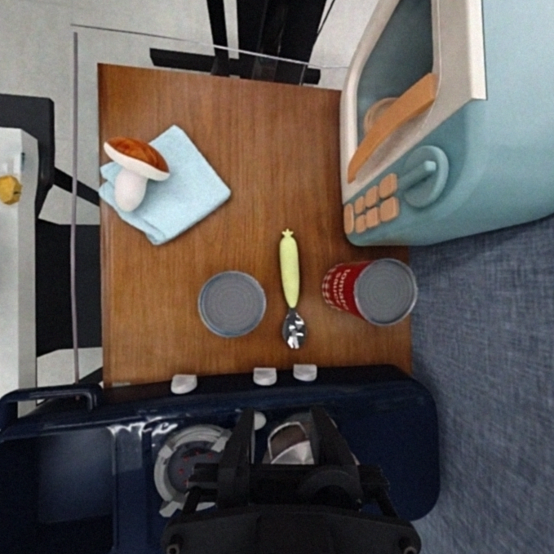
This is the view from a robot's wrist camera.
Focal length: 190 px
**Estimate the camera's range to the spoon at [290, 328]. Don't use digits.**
twenty-six centimetres

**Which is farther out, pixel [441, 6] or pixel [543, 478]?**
pixel [543, 478]

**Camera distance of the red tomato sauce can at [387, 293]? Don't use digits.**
nineteen centimetres

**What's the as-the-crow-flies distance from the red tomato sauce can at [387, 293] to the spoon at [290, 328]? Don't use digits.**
twelve centimetres

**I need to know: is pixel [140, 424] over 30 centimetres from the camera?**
nope

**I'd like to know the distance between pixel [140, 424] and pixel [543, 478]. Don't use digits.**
thirty-six centimetres

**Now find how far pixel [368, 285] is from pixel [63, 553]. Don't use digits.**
thirty-nine centimetres

